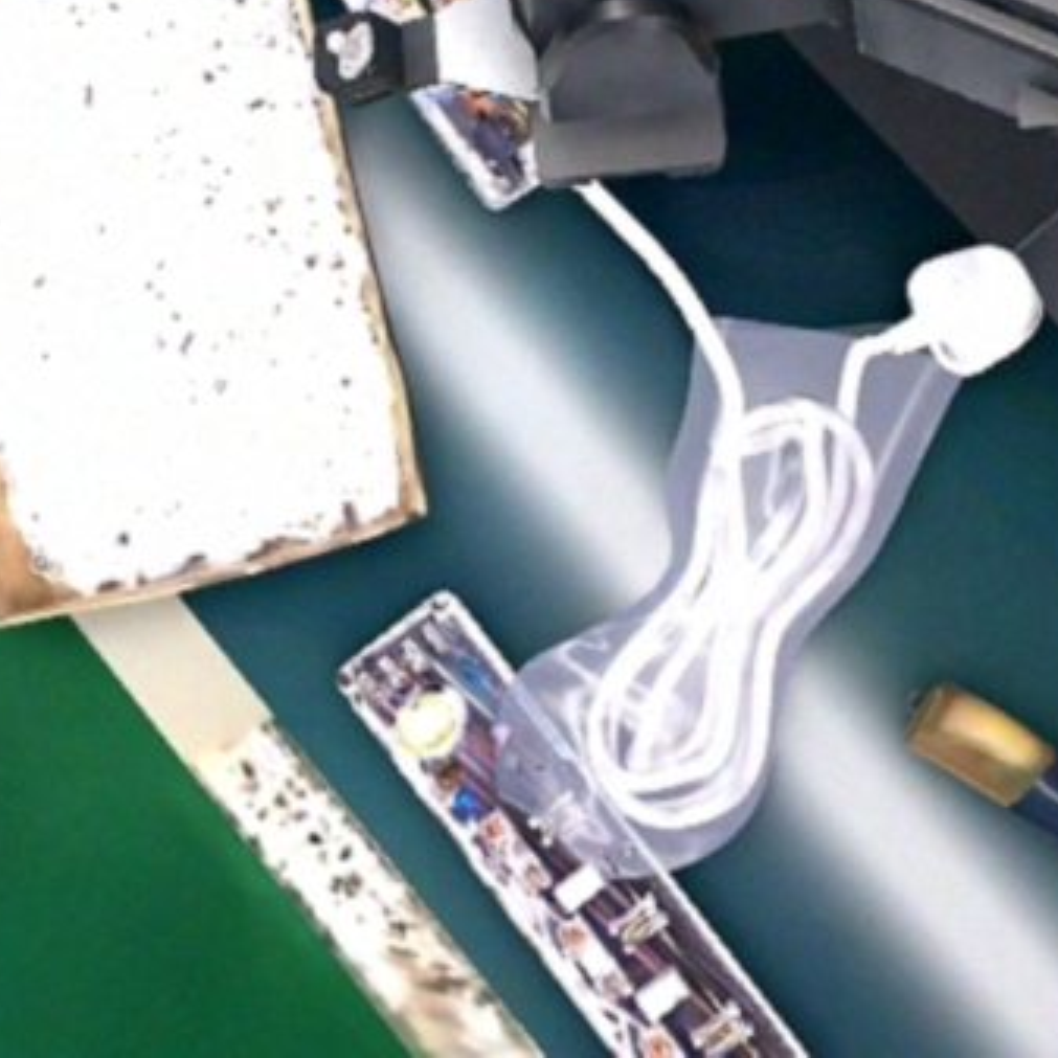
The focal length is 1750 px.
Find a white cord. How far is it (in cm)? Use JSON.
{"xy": [635, 240], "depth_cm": 73.4}
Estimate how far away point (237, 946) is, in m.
0.734
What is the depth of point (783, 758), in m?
0.717
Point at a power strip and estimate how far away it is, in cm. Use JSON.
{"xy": [657, 940], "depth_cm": 69.6}
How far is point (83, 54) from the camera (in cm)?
77.2
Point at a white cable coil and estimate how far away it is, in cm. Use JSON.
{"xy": [761, 507], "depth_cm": 70.9}
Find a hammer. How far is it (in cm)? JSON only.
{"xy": [1034, 767], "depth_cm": 68.2}
